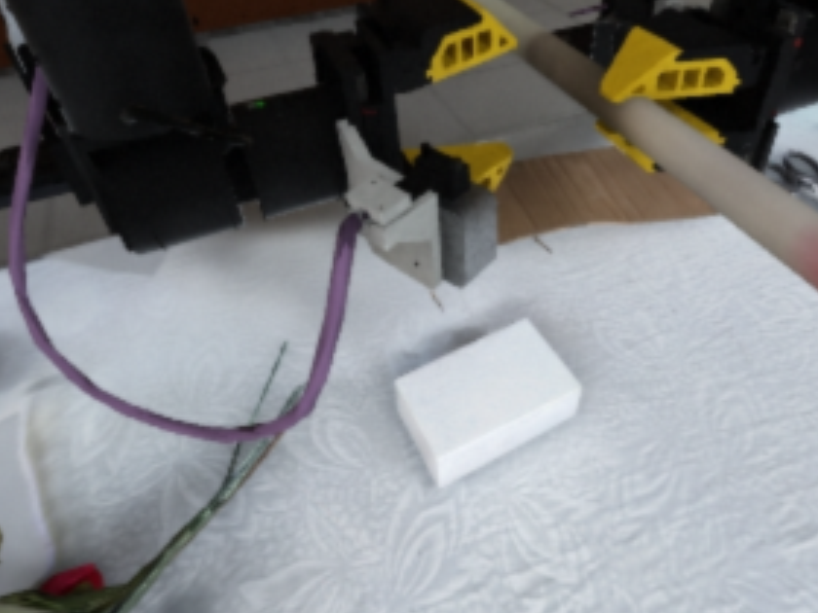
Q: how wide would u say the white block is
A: 65 millimeters
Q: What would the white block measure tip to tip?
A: 101 millimeters
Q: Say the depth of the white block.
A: 357 millimeters
